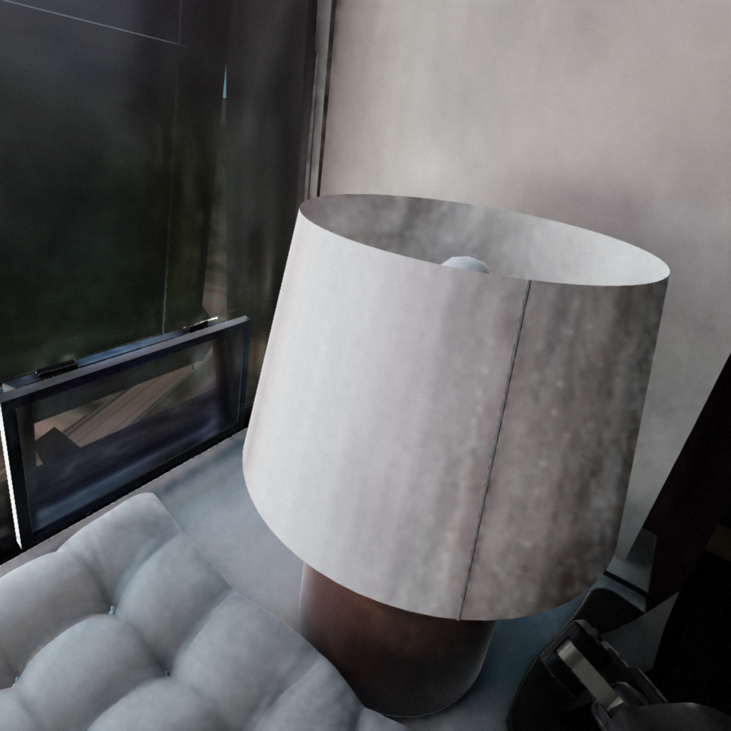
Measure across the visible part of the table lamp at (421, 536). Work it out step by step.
True size ≈ 38.7 cm
Edges: (387, 715), (486, 207)
Size in pixels = sqrt((486 - 387)^2 + (715 - 207)^2) = 518 px
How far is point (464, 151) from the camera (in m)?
0.490
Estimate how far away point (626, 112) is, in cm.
40.8
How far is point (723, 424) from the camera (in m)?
1.146
